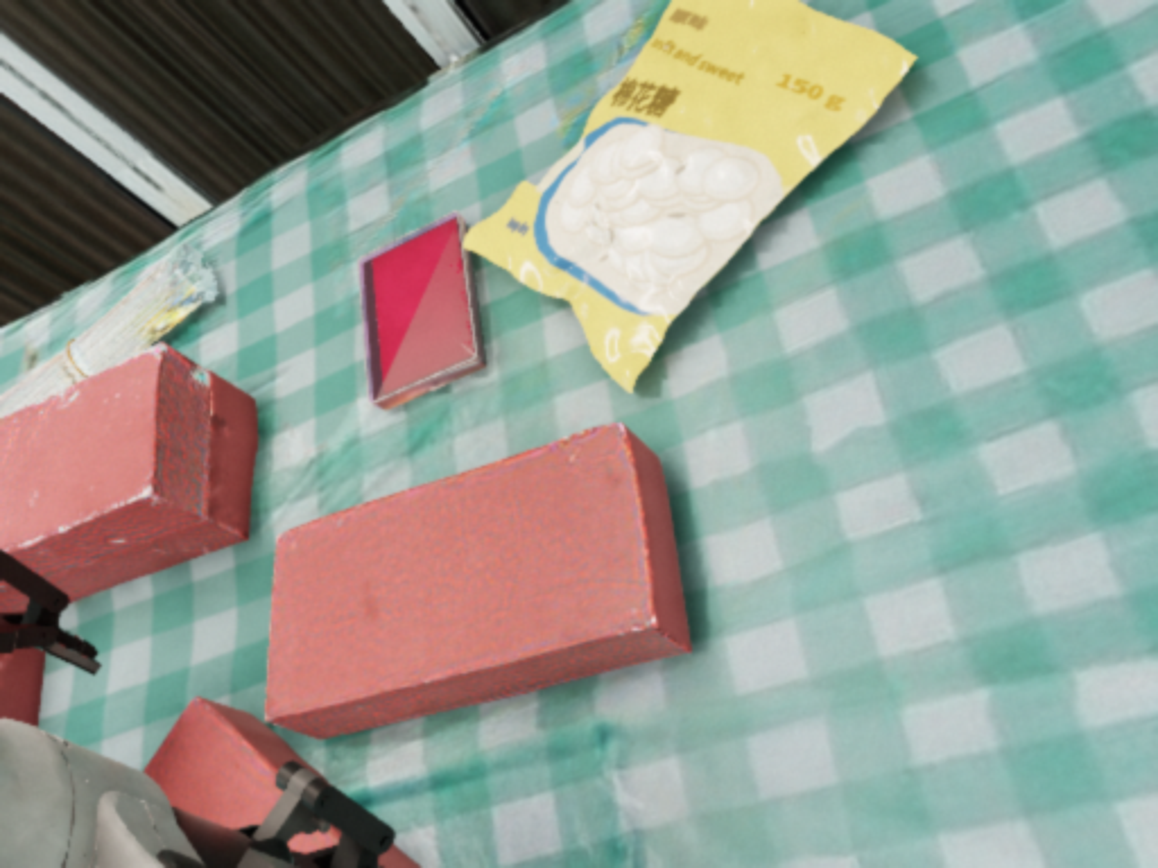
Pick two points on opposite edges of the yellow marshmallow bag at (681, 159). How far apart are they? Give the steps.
Physical size ≈ 23.0 cm
Edge pixels: (562, 298), (812, 9)
Apparent size = √((812 - 562)² + (298 - 9)²) = 382 px
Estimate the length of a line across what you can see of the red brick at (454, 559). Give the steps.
Physical size ≈ 12.4 cm
Edge pixels: (435, 481), (490, 701)
Apparent size = √((490 - 435)² + (701 - 481)²) = 227 px
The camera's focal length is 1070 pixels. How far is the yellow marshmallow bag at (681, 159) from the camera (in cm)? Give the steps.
Depth = focal length · physical size / apparent size = 1070 · 23.0 / 382 = 64.4 cm
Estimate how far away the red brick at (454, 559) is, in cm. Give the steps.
Depth = focal length · physical size / apparent size = 1070 · 12.4 / 227 = 58.4 cm
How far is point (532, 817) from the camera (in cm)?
54.4
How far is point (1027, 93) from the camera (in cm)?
58.2
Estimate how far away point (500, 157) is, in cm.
75.4
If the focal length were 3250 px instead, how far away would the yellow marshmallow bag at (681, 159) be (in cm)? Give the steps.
Depth = focal length · physical size / apparent size = 3250 · 23.0 / 382 = 195.7 cm
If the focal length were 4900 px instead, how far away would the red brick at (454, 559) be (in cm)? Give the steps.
Depth = focal length · physical size / apparent size = 4900 · 12.4 / 227 = 267.7 cm
